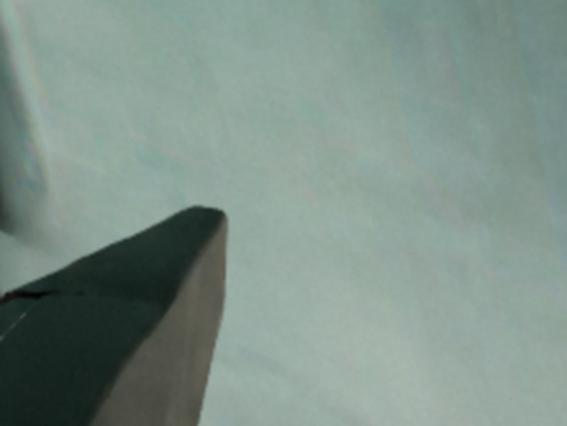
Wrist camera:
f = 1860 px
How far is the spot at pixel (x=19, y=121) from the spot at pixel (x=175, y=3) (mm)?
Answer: 119mm
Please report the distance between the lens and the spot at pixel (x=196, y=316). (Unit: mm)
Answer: 151mm
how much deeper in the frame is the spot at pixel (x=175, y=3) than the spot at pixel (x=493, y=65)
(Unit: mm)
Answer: 84mm
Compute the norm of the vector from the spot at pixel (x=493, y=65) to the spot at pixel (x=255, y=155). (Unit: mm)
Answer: 104mm
